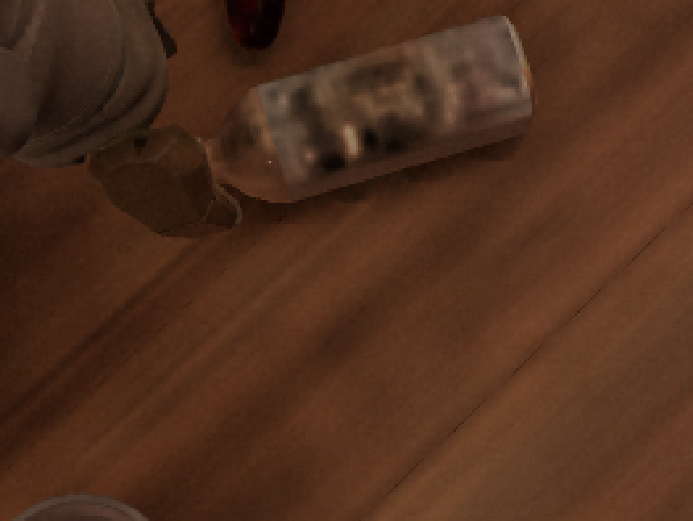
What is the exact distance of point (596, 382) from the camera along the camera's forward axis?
3.118 ft

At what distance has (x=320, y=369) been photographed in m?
0.959

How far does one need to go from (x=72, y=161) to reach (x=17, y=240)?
277mm

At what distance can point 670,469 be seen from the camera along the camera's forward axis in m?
0.937

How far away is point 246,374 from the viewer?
37.81 inches

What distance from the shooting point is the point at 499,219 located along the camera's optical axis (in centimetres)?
97.6

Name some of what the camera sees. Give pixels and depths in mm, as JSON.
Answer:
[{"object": "bottle", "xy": [288, 124], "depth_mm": 928}]

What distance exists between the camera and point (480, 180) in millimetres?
982

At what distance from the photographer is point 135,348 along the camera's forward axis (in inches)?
38.06

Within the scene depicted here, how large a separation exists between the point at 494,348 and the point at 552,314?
39 mm

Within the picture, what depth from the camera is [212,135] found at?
99.6 centimetres

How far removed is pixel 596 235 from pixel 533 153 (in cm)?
6.1

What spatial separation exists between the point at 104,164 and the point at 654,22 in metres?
0.401

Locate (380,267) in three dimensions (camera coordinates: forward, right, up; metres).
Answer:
(0.972, 0.020, -0.004)

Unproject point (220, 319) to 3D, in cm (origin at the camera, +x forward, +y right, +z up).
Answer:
(96.9, -7.2, -3.4)
